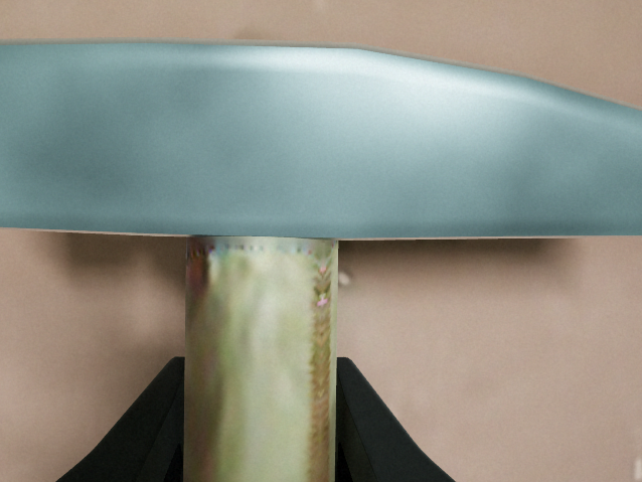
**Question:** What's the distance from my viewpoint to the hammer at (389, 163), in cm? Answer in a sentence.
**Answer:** I'd estimate 8.1 cm.

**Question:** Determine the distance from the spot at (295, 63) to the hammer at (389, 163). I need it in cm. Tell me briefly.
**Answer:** Close to 1.8 cm.

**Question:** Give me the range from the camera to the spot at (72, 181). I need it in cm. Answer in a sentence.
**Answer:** The camera is 7.9 cm from the spot at (72, 181).

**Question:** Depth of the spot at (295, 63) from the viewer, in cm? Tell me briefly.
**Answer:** Roughly 7.7 cm.

